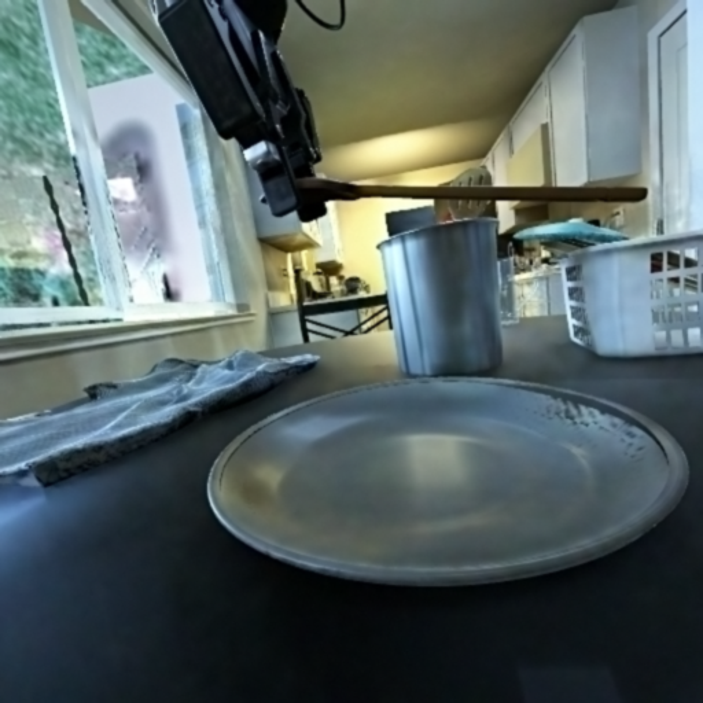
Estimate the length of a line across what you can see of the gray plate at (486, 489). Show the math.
Actual span ≈ 17.1 cm
Edge pixels: (208, 481), (687, 481)
Span in pixels = 687 - 208 = 479 px
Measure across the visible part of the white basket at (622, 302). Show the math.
Actual span ≈ 11.7 cm
Edge pixels: (625, 240), (643, 356)
Span in pixels = √((643 - 625)² + (356 - 240)²) = 117 px
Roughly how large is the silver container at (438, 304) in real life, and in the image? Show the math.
Actual span ≈ 16.2 cm
Edge pixels: (436, 224), (461, 374)
Span in pixels = √((461 - 436)² + (374 - 224)²) = 152 px
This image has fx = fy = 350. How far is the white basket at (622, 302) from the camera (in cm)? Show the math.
Depth = focal length · actual span / span in pixels = 350 · 11.7 / 117 = 35.0 cm
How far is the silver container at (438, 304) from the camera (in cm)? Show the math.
Depth = focal length · actual span / span in pixels = 350 · 16.2 / 152 = 37.3 cm
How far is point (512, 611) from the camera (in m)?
0.100
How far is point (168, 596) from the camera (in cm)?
12.4
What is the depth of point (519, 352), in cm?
47.0
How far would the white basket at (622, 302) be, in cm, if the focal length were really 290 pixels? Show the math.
Depth = focal length · actual span / span in pixels = 290 · 11.7 / 117 = 29.0 cm
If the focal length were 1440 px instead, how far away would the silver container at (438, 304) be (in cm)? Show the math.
Depth = focal length · actual span / span in pixels = 1440 · 16.2 / 152 = 153.5 cm
